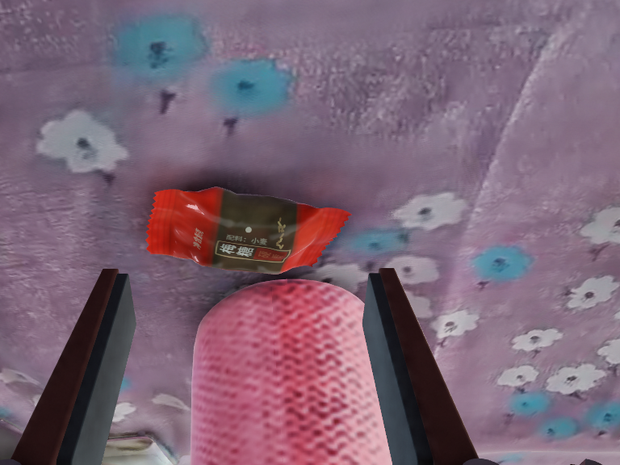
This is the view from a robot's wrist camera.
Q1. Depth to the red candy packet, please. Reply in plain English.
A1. The red candy packet lies at roughly 0.184 m from the camera.

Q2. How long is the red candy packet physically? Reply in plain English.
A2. In the real world, the longest dimension of the red candy packet is about 0.063 m.

